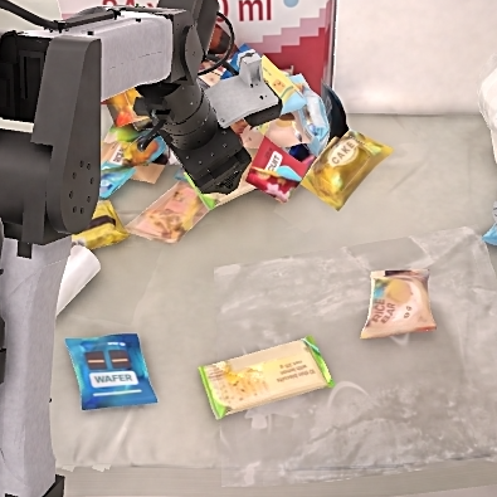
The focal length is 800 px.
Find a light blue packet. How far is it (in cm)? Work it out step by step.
Position in the image: (310, 116)
Endpoints: (305, 87), (322, 150)
Apparent span = √((322 − 305)² + (150 − 87)²) = 65 px
True span ≈ 8.0 cm
Depth = focal length × true span / apparent span = 800 × 8.0 / 65 = 98.5 cm
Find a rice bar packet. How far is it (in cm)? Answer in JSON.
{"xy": [405, 308], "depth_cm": 80.7}
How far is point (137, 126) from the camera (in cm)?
102.1
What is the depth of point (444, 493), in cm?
125.6
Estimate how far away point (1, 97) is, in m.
0.536
